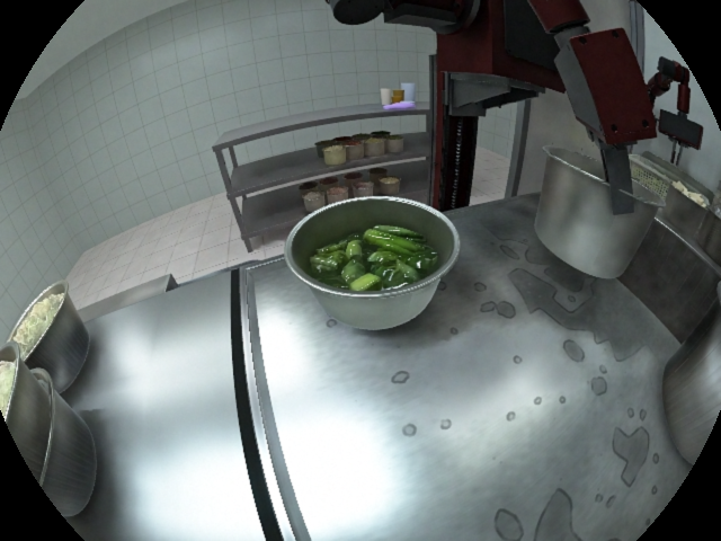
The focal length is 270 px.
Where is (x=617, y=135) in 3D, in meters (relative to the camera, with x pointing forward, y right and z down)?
(0.096, 0.164, -0.086)

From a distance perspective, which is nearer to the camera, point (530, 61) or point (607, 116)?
point (607, 116)

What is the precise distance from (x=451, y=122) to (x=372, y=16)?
0.489 m

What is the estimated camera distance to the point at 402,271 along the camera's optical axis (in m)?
0.252

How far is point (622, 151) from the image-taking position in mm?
133

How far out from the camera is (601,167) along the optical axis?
254 mm

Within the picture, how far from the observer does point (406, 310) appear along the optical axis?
0.733 feet

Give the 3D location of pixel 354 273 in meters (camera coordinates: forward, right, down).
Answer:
(0.257, -0.006, 0.003)

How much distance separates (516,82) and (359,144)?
1.479m

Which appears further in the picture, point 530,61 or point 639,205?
point 530,61

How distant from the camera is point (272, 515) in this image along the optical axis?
4.94 inches

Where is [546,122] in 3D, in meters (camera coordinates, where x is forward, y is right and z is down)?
(0.722, 0.705, -0.560)

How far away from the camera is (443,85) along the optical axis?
601 mm

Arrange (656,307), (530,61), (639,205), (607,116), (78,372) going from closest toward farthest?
1. (607,116)
2. (639,205)
3. (78,372)
4. (530,61)
5. (656,307)

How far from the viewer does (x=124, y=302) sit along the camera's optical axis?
48.2 centimetres

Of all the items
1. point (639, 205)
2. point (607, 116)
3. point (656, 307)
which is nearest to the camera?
point (607, 116)

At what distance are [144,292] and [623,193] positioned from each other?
862 millimetres

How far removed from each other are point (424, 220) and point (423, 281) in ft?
0.381

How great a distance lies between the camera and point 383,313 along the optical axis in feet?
0.715

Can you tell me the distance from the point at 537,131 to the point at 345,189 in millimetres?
1439

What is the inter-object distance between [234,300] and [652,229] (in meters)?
1.034

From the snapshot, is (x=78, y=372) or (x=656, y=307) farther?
(x=656, y=307)

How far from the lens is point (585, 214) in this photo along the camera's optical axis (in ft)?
0.656
